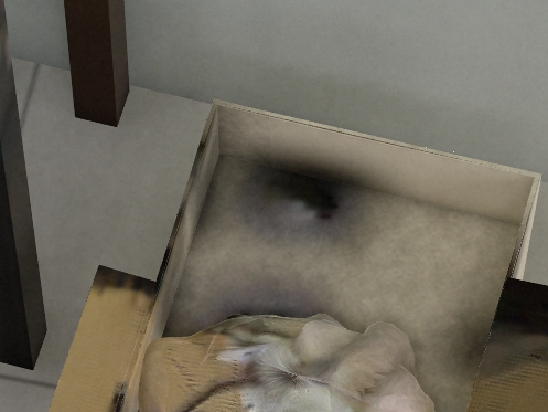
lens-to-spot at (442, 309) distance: 2.34 metres.
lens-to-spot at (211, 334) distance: 2.29 metres.
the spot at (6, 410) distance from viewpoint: 2.48 metres.
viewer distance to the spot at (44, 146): 2.60 metres.
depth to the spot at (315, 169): 2.39 metres.
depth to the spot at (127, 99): 2.63 metres.
